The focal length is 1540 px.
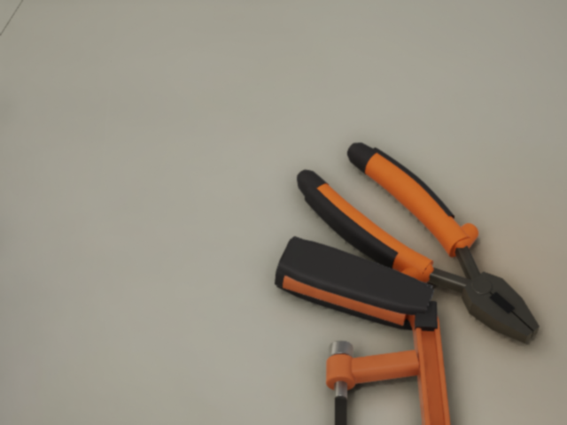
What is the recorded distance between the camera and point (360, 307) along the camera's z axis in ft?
2.725

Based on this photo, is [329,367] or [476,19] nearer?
[329,367]

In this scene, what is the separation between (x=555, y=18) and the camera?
999 millimetres

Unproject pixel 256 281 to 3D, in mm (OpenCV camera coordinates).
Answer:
(-15, 38, 853)

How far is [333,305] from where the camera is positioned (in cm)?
83.8

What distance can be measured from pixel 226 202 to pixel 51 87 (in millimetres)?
136

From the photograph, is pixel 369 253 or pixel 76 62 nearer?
pixel 369 253

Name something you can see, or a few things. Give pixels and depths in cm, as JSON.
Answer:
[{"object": "orange hacksaw", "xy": [396, 302], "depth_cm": 82.2}]

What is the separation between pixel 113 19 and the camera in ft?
3.190

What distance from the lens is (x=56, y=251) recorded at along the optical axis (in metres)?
0.857

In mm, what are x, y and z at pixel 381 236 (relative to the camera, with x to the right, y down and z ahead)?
(54, 14, 857)

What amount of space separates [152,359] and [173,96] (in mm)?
190

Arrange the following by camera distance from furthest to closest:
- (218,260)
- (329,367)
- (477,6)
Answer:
(477,6) > (218,260) > (329,367)

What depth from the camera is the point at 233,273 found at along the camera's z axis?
2.807 ft

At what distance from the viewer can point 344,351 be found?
0.807m

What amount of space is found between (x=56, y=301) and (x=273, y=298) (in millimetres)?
118

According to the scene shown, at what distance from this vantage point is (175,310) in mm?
838

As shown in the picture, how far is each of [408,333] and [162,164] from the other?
17.9cm
